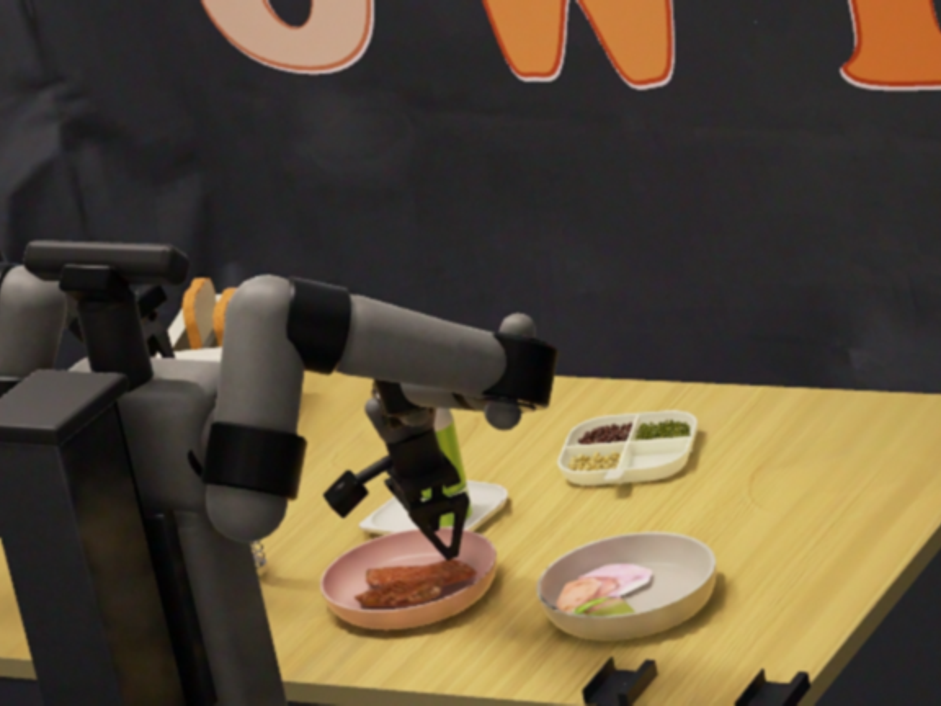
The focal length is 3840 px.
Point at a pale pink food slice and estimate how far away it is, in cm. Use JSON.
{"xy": [636, 576], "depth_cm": 420.7}
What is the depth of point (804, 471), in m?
4.39
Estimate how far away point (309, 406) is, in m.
4.83
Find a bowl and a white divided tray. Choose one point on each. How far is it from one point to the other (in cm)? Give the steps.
Bowl: pixel (673, 556), depth ~ 422.8 cm
White divided tray: pixel (662, 458), depth ~ 449.0 cm
Gap across the image ~ 10.1 cm
Depth gap = 449.0 - 422.8 = 26.2 cm
Total distance = sqrt(gap across the image**2 + depth gap**2) = sqrt(10.1**2 + 26.2**2) = 28.1 cm
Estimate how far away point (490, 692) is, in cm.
404.4
